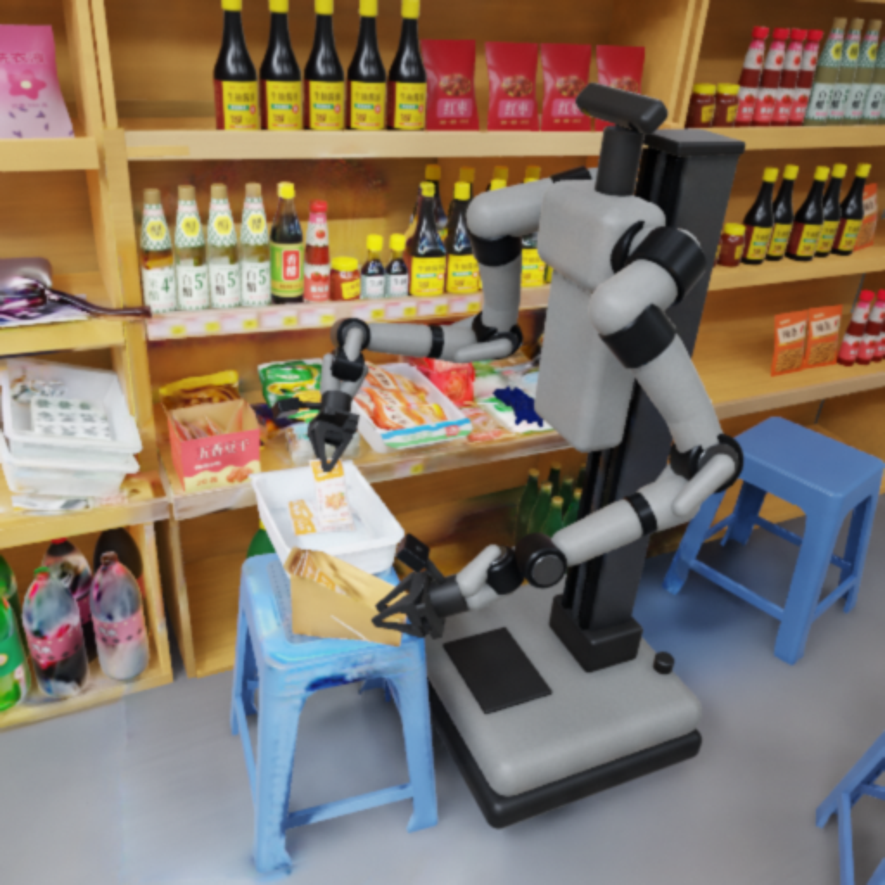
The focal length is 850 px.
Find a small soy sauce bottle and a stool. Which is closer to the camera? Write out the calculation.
Small soy sauce bottle: pixel (375, 273), depth ≈ 175.1 cm
Stool: pixel (794, 477), depth ≈ 196.0 cm
Comparison: 175.1 < 196.0
Closer: small soy sauce bottle
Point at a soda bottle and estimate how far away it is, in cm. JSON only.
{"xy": [120, 635], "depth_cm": 175.4}
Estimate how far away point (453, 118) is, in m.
1.729
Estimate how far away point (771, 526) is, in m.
2.375
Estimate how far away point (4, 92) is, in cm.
136.8
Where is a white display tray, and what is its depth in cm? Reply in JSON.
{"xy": [429, 391], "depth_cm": 203.3}
